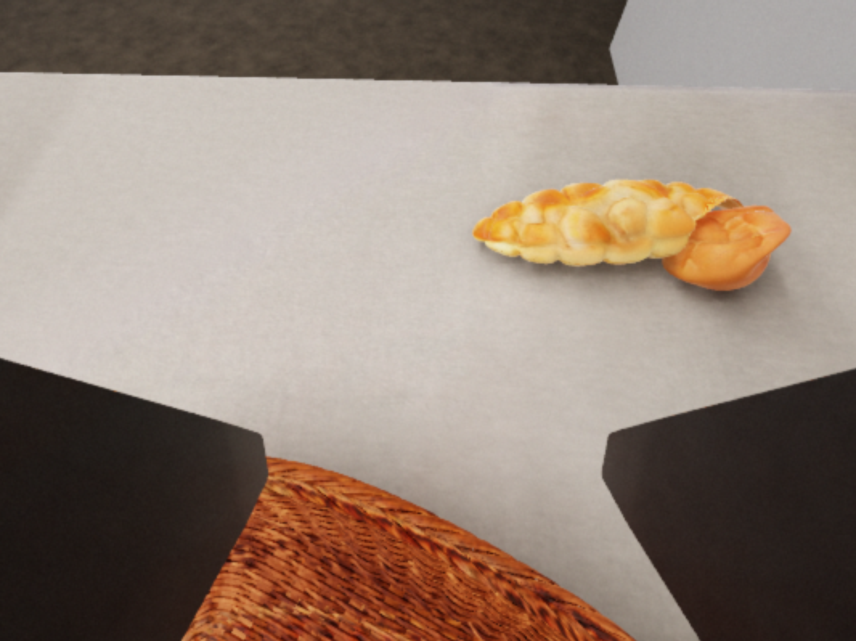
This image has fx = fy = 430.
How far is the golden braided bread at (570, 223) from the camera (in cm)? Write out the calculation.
Actual size: about 16.2 cm
Endpoints: (473, 227), (700, 219)
Size in the image = sqrt((700 - 473)^2 + (227 - 219)^2) = 227 px
Depth = focal length * actual size / size in the image = 430 * 16.2 / 227 = 30.7 cm
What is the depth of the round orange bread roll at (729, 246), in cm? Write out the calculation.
Actual size: about 7.6 cm
Endpoints: (694, 284), (767, 207)
Size in the image = sqrt((767 - 694)^2 + (284 - 207)^2) = 106 px
Depth = focal length * actual size / size in the image = 430 * 7.6 / 106 = 30.8 cm
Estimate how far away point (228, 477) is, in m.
0.077
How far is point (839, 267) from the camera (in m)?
0.332
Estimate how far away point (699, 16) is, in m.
1.162
